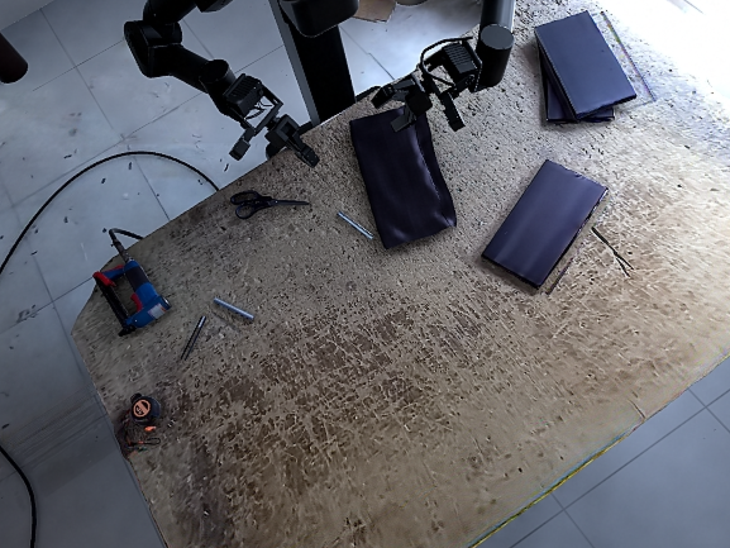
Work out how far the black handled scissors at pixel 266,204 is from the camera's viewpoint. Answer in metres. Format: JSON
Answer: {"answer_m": 1.64}
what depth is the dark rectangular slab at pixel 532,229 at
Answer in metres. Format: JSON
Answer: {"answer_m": 1.48}
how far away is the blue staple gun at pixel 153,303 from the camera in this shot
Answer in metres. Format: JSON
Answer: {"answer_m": 1.53}
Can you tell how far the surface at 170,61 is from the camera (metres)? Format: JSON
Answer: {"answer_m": 1.51}
